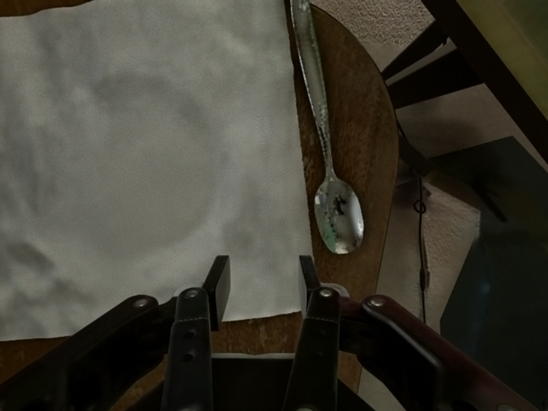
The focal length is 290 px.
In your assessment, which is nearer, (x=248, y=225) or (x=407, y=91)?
(x=248, y=225)

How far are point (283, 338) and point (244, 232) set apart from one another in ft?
0.382

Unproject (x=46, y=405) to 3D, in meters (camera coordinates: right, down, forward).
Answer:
(-0.055, 0.048, 0.069)

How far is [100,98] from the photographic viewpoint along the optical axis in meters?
0.242

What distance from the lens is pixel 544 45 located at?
0.196m

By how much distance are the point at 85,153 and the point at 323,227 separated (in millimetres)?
216

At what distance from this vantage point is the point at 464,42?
260mm

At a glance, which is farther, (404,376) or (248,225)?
(248,225)

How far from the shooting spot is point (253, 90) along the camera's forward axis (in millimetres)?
236

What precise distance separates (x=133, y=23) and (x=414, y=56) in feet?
2.803

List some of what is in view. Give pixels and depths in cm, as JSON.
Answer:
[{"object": "silver spoon", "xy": [344, 223], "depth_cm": 25.3}]

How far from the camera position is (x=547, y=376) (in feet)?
3.900

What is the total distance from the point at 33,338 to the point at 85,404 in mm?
277

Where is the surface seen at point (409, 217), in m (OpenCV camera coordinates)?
(0.502, 0.043, 1.066)

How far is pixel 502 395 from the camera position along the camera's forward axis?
0.071 metres

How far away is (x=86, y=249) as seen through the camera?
0.878ft

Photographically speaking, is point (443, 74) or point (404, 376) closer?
point (404, 376)

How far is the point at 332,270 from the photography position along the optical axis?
10.66 inches
